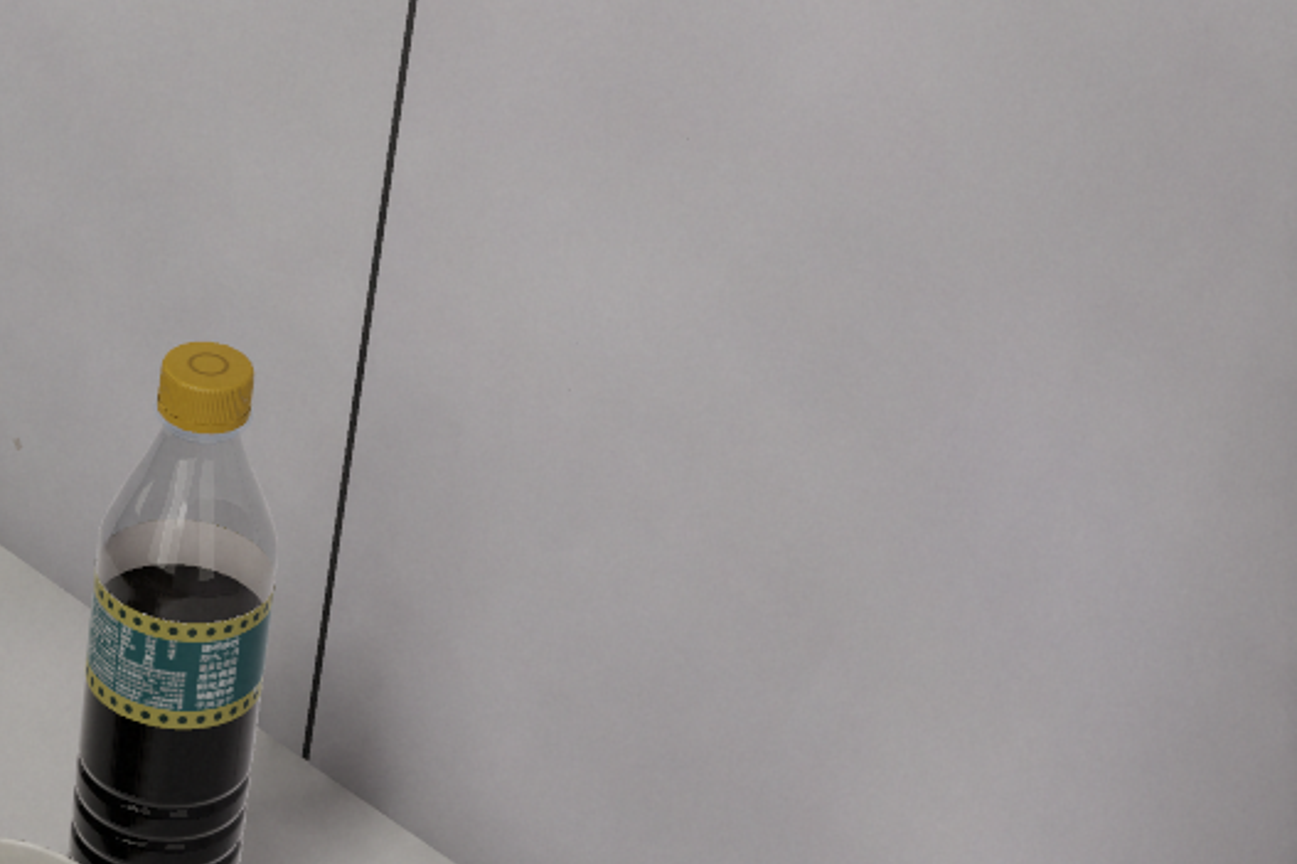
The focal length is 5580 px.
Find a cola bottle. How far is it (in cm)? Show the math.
Pixel: (134, 779)
Edge pixels: (88, 620), (267, 641)
Size in the image = √((267 - 88)² + (641 - 620)²) = 180 px
True size ≈ 6.0 cm
Distance from the camera = focal length · true size / size in the image = 5580 · 6.0 / 180 = 186.0 cm
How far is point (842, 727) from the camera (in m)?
1.848
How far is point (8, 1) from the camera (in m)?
2.030
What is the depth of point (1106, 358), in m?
1.717
